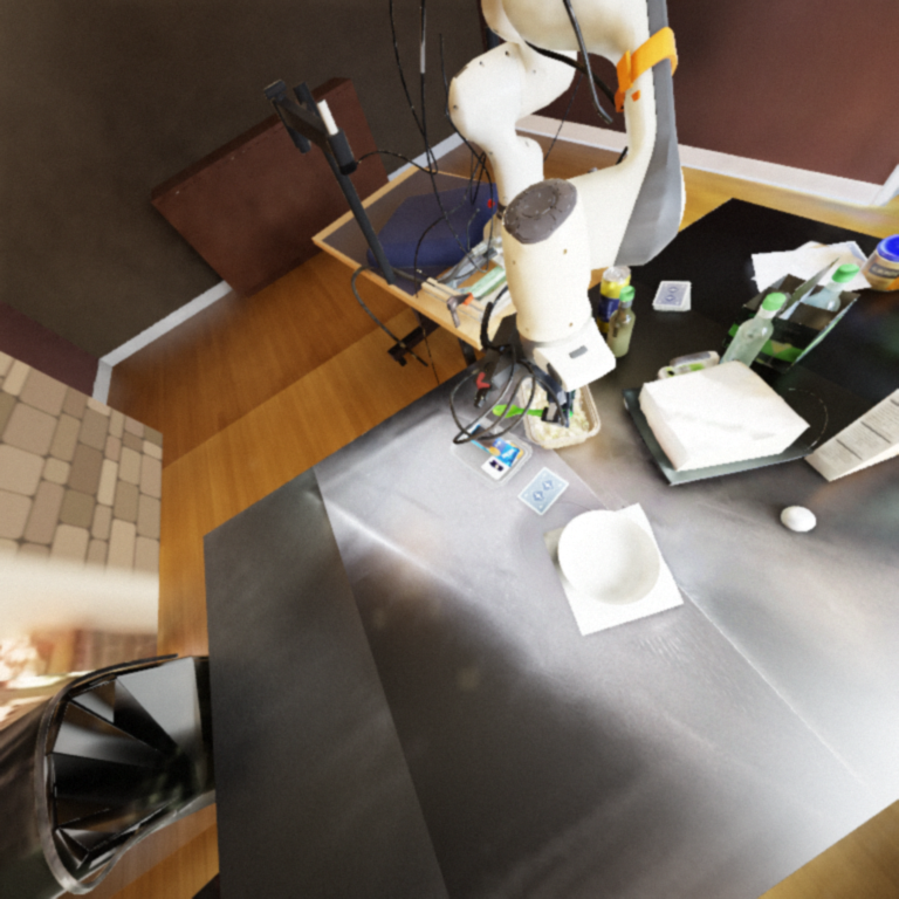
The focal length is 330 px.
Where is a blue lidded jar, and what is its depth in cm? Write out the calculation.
Position in the image: (876, 268)
Endpoints: (879, 254), (879, 291)
Apparent span = 291 - 254 = 37 px
Real span ≈ 7.3 cm
Distance = focal length × real span / apparent span = 330 × 7.3 / 37 = 65.1 cm
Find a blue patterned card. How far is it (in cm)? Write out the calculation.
Position in the image: (540, 486)
Endpoints: (529, 506), (556, 475)
Apparent span = √((556 - 529)² + (506 - 475)²) = 41 px
Real span ≈ 8.7 cm
Distance = focal length × real span / apparent span = 330 × 8.7 / 41 = 70.0 cm
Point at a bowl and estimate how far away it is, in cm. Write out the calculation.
Position in the image: (615, 575)
Endpoints: (609, 510), (609, 606)
Apparent span = 606 - 510 = 96 px
Real span ≈ 15.4 cm
Distance = focal length × real span / apparent span = 330 × 15.4 / 96 = 52.9 cm
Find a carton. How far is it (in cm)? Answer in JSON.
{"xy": [866, 436], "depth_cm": 45.7}
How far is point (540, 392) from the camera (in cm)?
73.1
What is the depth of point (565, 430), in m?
0.668
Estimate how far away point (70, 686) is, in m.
0.530
